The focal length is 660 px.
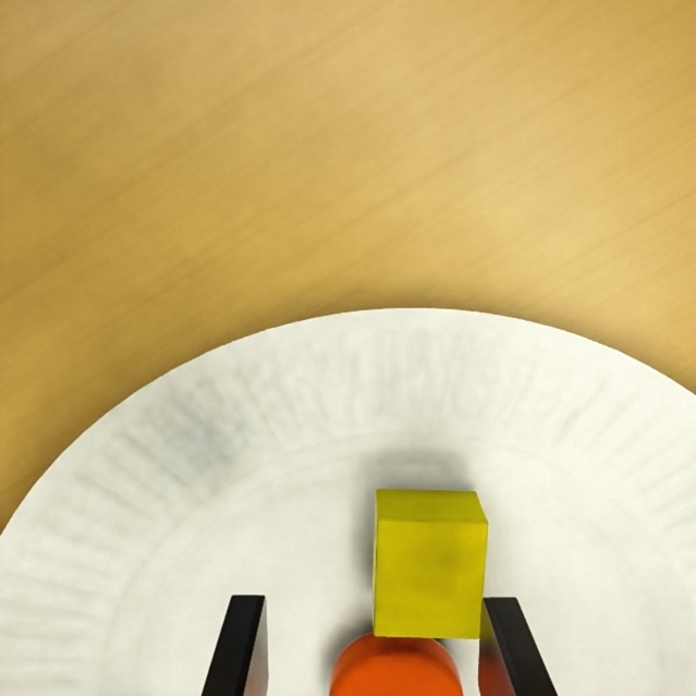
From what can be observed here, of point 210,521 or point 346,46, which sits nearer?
point 346,46

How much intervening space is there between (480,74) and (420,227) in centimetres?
3.6

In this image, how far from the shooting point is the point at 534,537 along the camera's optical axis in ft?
0.569

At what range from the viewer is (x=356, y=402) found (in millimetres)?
154

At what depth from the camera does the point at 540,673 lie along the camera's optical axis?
0.356 feet

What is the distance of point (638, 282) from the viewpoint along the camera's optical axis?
159mm

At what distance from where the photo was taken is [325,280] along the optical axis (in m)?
0.160

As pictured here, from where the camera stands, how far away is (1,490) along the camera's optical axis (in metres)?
0.175

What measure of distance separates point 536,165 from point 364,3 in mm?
53

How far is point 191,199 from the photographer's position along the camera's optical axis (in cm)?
15.7

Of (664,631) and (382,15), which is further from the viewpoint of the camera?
(664,631)

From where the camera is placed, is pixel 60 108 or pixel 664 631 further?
pixel 664 631

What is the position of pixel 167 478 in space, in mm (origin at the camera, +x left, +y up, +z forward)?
(43, -31, 157)

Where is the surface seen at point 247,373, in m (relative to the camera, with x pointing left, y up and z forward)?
(0.022, -0.006, 0.147)

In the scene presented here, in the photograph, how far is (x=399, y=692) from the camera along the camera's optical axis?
0.560ft

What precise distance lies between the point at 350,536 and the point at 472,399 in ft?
0.171
